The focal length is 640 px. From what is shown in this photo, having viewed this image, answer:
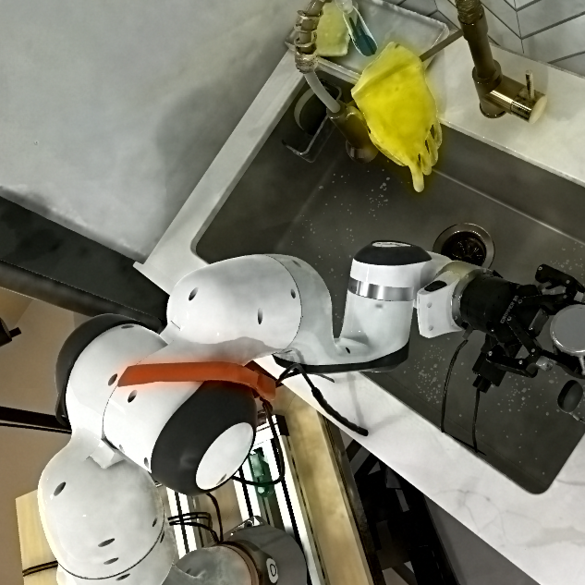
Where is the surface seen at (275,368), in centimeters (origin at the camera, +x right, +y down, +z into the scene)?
(-2.5, 12.0, 102.4)

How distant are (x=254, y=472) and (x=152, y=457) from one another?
2.055 feet

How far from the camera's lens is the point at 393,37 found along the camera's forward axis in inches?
42.61

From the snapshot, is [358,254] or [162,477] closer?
[162,477]

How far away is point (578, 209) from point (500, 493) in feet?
1.519

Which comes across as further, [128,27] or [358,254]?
[128,27]

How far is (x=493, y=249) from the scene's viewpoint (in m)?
1.169

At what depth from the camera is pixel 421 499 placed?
65.55 inches

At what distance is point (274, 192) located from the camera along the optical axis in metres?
1.266

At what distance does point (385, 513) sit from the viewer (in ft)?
5.681

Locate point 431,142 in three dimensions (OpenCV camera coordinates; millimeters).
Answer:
(203, -219, 921)

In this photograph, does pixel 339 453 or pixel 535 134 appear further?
pixel 339 453

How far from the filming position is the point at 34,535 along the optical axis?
4.468 feet

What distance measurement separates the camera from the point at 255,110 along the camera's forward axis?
3.880 feet

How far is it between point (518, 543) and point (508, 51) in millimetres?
731

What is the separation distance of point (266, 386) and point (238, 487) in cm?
60.4

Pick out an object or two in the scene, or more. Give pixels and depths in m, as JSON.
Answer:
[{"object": "tap", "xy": [473, 25], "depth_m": 0.785}, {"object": "yellow rubber glove", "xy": [398, 70], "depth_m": 0.824}]

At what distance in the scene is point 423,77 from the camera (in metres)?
0.829
